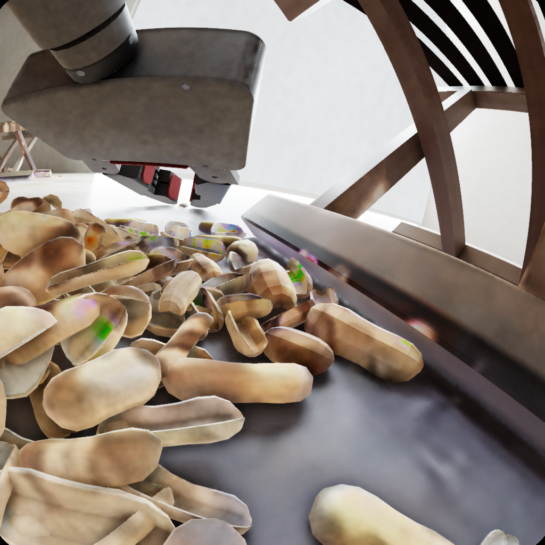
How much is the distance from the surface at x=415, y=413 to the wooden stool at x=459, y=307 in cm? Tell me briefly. Close to 4.0 cm.
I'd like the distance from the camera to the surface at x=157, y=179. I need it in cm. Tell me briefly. 31.9 cm, roughly.
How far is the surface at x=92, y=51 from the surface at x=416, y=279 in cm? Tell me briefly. roughly 17.3 cm
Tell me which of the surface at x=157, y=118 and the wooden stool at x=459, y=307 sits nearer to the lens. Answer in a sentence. That's the wooden stool at x=459, y=307.
